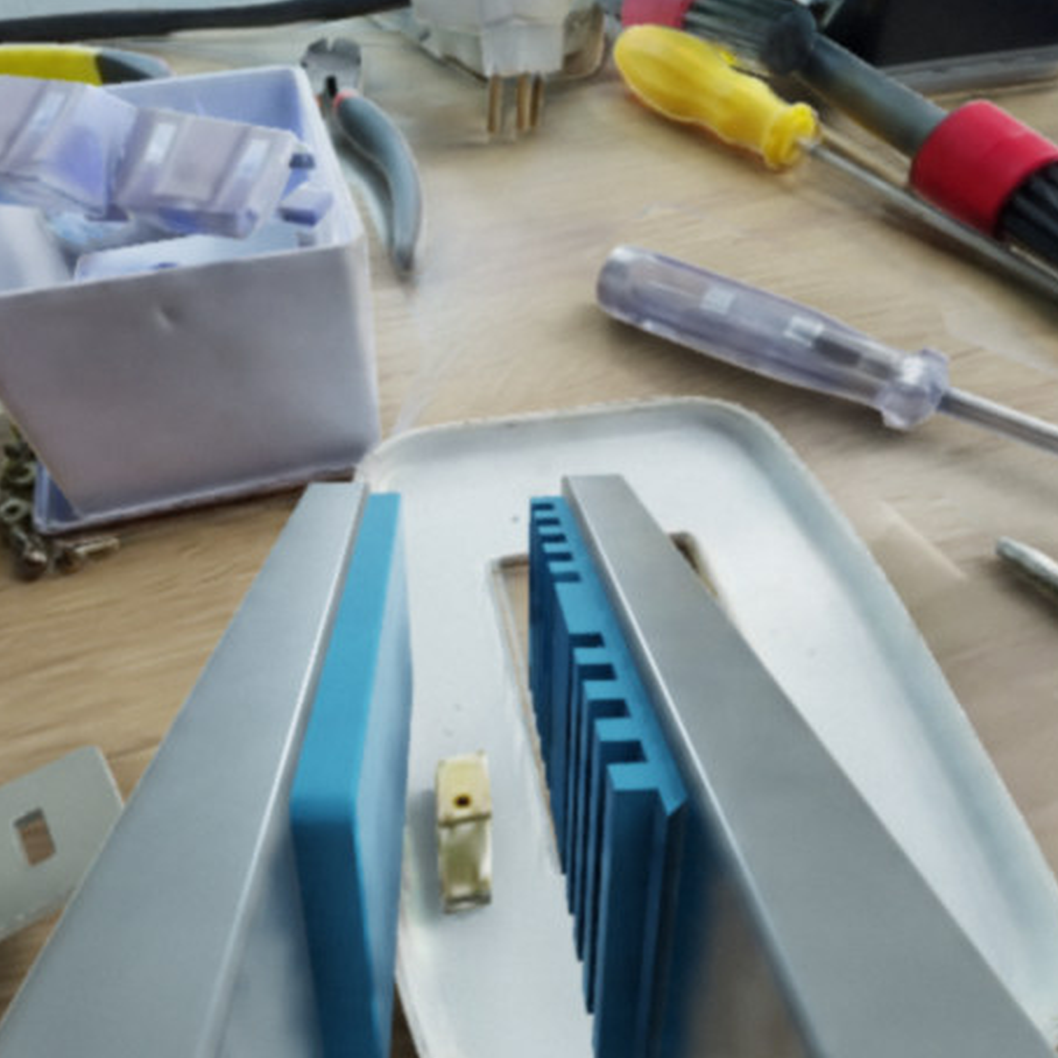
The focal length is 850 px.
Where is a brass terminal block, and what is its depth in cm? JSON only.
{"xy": [467, 837], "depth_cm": 11.7}
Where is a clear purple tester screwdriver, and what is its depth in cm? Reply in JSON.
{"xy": [709, 322], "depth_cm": 19.0}
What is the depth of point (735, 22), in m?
0.278
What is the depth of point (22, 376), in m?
0.136
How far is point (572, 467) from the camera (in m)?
0.174
